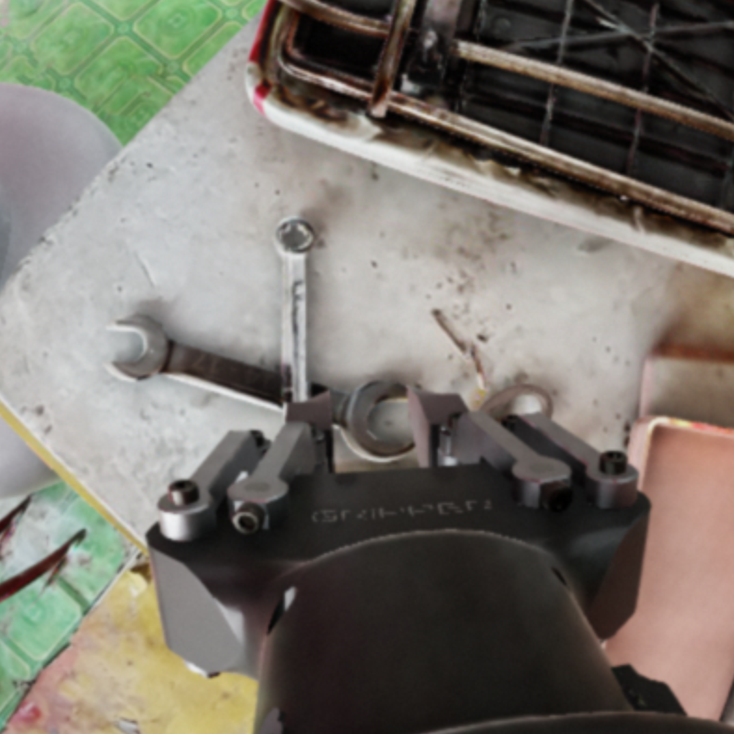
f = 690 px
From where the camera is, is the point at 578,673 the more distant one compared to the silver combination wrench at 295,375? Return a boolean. false
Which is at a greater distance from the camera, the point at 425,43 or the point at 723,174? point at 723,174
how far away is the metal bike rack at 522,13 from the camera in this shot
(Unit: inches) 10.6
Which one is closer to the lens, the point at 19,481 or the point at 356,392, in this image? point at 356,392
